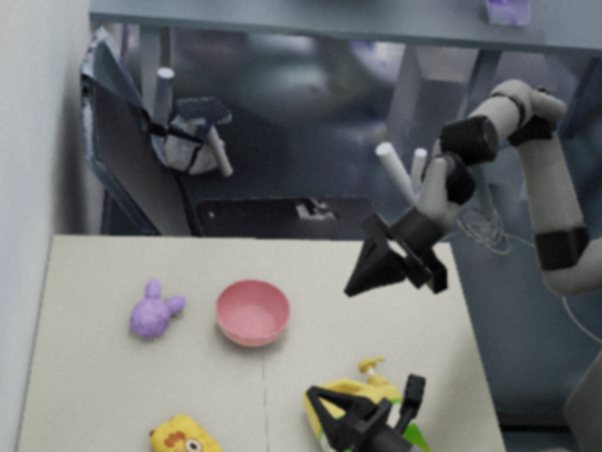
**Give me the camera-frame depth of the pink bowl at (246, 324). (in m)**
1.46 meters

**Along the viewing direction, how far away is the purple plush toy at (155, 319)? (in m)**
1.39 meters

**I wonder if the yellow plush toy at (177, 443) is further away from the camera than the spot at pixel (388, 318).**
no

